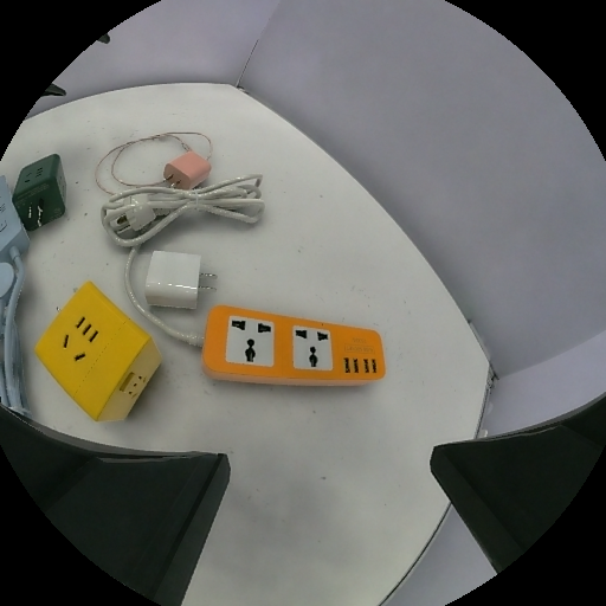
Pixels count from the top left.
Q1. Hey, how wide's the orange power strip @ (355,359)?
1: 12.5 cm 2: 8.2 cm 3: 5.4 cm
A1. 3: 5.4 cm

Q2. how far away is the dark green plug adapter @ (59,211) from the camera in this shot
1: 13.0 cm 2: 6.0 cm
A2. 1: 13.0 cm

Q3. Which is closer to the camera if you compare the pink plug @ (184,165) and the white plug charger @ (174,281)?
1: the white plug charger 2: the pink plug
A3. 1: the white plug charger

